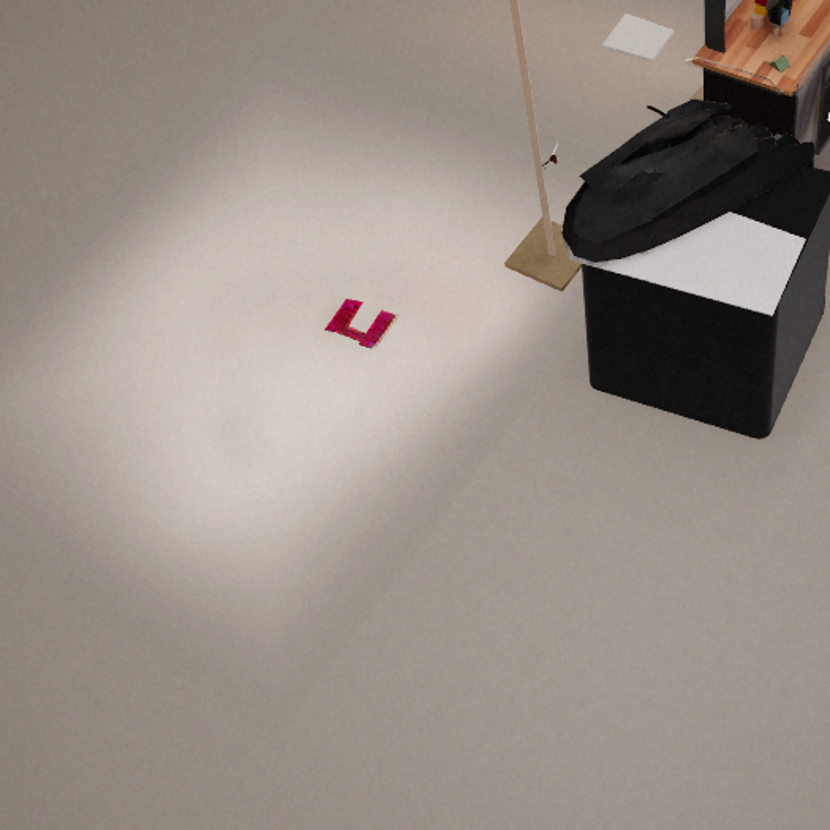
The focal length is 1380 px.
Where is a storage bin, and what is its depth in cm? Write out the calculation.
Pixel: (686, 345)
Endpoints: (586, 339), (825, 295)
Size in the image = sqrt((825 - 586)^2 + (339 - 295)^2) = 243 px
True size ≈ 57.3 cm
Distance = focal length * true size / size in the image = 1380 * 57.3 / 243 = 325.4 cm
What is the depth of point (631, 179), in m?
2.996
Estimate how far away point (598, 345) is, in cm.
320.0
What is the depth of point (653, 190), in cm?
296.9
